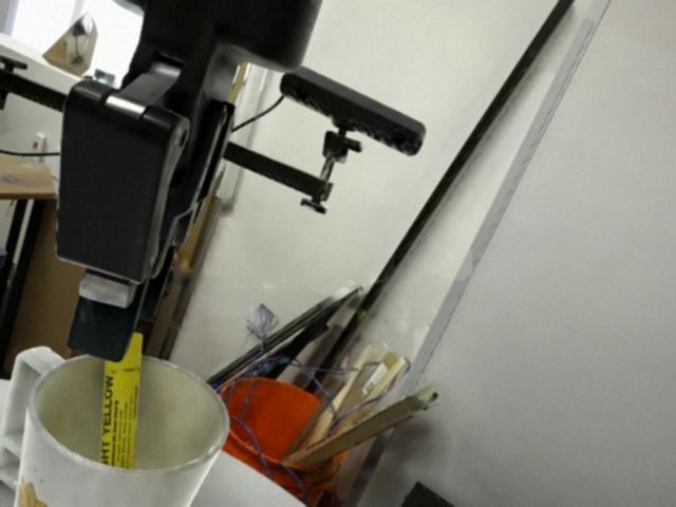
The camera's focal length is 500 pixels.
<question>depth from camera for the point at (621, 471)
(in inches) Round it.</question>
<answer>31 in</answer>
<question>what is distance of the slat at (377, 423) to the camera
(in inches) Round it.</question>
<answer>34 in</answer>
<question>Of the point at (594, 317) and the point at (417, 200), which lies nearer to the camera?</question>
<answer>the point at (594, 317)</answer>
